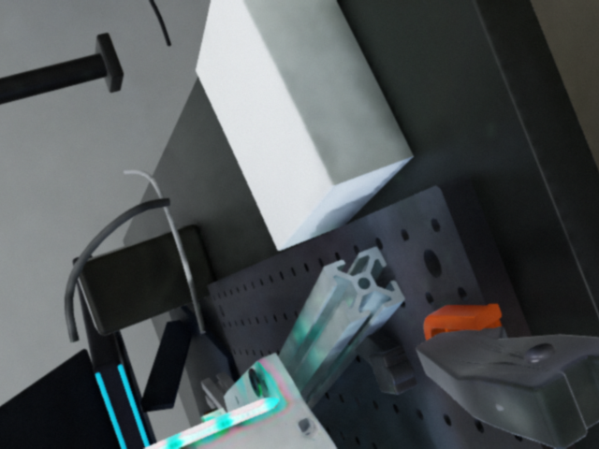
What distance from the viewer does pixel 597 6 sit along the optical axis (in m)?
1.174

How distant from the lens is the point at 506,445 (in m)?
0.270

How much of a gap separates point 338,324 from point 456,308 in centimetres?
6.2

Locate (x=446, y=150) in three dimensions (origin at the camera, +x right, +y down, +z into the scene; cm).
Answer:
(5.1, -2.6, 26.3)

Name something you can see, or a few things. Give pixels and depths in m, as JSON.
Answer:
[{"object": "white box", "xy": [349, 85], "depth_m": 0.287}]

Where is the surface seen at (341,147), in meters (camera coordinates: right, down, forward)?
(0.015, -0.028, 0.278)

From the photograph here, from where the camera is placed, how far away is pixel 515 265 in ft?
0.816

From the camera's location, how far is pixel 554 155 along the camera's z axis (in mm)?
222

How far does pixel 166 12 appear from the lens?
1.404 m

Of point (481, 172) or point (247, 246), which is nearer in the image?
point (481, 172)

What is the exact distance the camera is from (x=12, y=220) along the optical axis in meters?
1.298

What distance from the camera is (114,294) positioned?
660 millimetres

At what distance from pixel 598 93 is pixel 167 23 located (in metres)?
0.764

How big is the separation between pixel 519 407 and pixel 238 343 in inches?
18.63

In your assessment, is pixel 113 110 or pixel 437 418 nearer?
pixel 437 418

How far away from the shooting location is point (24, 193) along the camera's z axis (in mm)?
1306

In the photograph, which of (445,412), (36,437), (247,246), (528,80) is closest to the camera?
(528,80)
